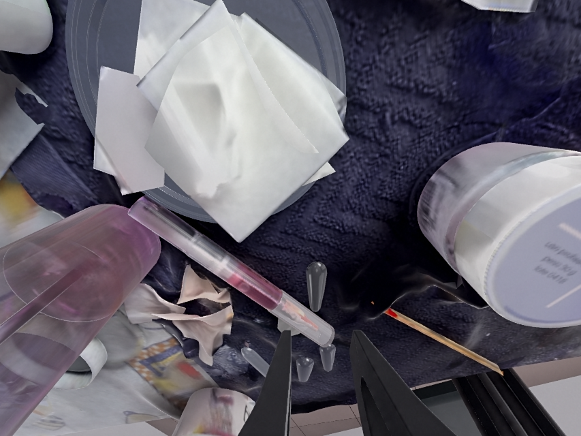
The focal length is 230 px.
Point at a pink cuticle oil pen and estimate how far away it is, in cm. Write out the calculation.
Pixel: (228, 272)
Endpoints: (134, 202), (278, 302)
Span in pixels = sqrt((278 - 134)^2 + (302 - 202)^2) = 175 px
Actual span ≈ 8.1 cm
Distance from the camera = focal length * actual span / span in pixels = 230 * 8.1 / 175 = 10.6 cm
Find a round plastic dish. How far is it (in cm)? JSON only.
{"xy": [86, 24], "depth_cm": 7.6}
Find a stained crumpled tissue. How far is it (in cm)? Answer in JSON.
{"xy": [141, 303], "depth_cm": 12.3}
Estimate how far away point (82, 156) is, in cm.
10.0
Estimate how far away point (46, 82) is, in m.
0.089
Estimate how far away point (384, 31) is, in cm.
7.7
